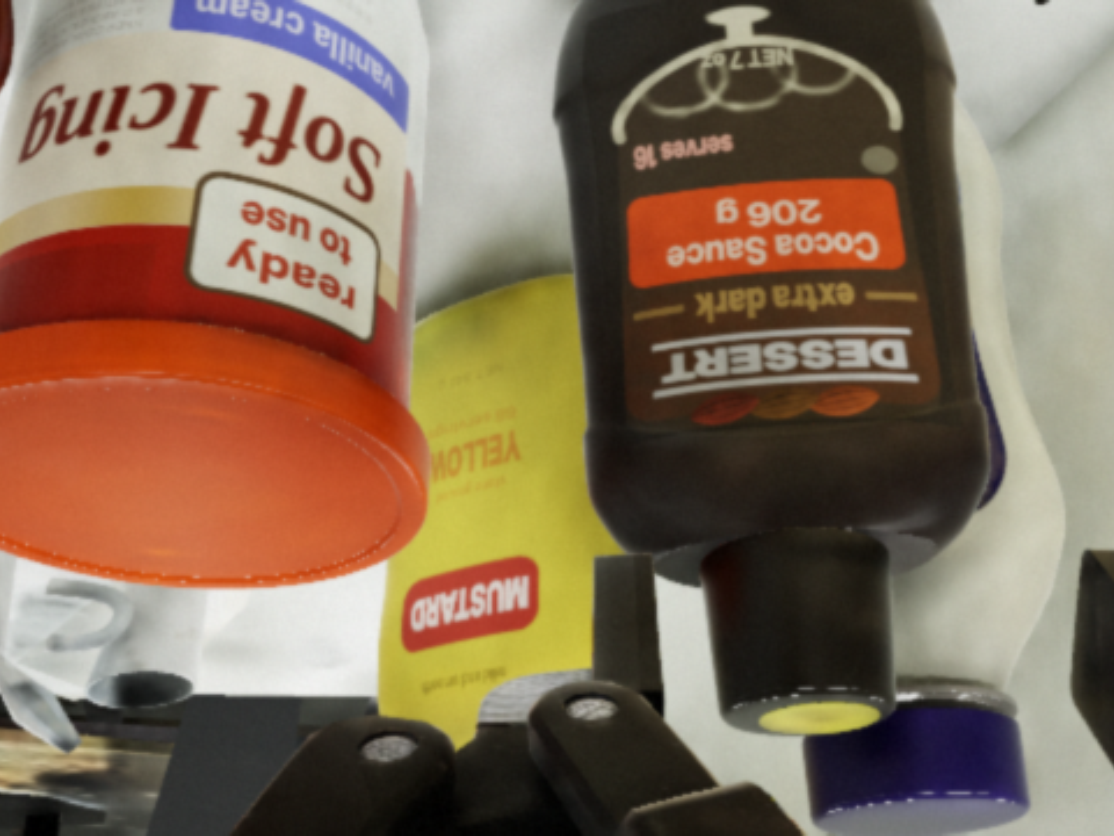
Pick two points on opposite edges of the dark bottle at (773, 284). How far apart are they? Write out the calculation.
Real size ~ 7.1 cm
Edge pixels: (575, 302), (967, 267)
Apparent size = sqrt((967 - 575)**2 + (302 - 267)**2) = 394 px
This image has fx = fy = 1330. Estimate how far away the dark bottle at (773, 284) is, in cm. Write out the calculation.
Distance from the camera = focal length * real size / apparent size = 1330 * 7.1 / 394 = 24.0 cm
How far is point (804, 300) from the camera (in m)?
0.232
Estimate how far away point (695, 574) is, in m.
0.229
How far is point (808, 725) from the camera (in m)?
0.217
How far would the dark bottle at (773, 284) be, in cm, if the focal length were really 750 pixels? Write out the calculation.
Distance from the camera = focal length * real size / apparent size = 750 * 7.1 / 394 = 13.5 cm
